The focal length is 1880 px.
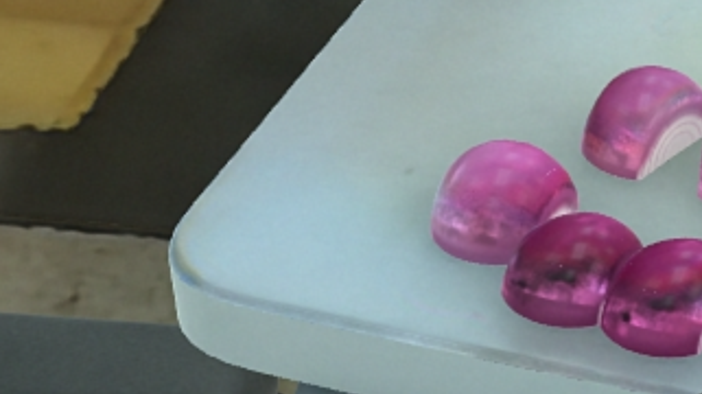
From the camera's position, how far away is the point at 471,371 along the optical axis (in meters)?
0.54

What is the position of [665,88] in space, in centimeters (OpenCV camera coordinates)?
(10.2, -3.5, 60.2)

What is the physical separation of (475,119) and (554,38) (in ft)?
0.20

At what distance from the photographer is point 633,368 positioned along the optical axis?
0.53 meters

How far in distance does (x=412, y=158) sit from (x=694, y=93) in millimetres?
95

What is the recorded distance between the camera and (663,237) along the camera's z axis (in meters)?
0.58

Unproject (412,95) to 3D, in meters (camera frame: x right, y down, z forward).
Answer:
(0.021, -0.035, 0.653)

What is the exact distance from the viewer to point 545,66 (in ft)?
2.18

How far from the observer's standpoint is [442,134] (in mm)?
632

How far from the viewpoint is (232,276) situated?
574mm

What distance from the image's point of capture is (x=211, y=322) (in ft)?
1.89

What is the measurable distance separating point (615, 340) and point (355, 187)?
114 millimetres

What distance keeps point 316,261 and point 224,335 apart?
0.117 ft

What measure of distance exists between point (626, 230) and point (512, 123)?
3.65 inches

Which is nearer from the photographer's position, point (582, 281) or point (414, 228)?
point (582, 281)

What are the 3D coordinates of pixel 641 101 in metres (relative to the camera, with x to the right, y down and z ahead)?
(0.093, -0.030, 0.598)

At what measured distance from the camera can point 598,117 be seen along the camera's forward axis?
0.60m

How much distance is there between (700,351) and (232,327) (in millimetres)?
141

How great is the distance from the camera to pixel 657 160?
0.61 metres

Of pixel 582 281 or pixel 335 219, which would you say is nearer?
pixel 582 281
